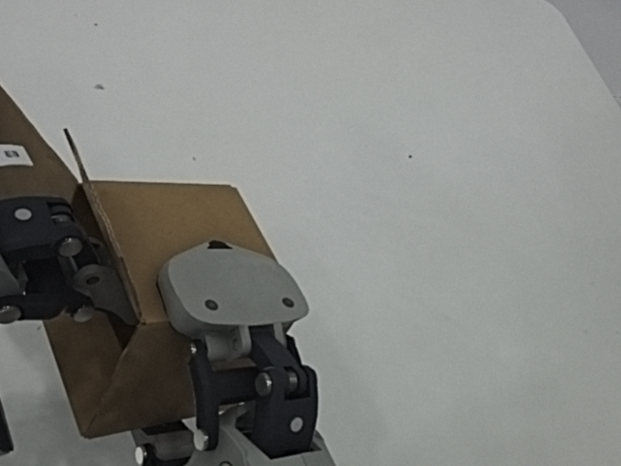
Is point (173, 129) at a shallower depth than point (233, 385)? No.
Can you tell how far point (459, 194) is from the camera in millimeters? 574 millimeters.
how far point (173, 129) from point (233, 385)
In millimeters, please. 327 millimeters.
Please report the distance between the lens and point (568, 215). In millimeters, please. 581 millimeters.
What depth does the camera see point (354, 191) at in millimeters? 556 millimeters.
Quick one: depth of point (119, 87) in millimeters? 583 millimeters.
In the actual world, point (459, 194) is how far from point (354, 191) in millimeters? 85 millimeters.
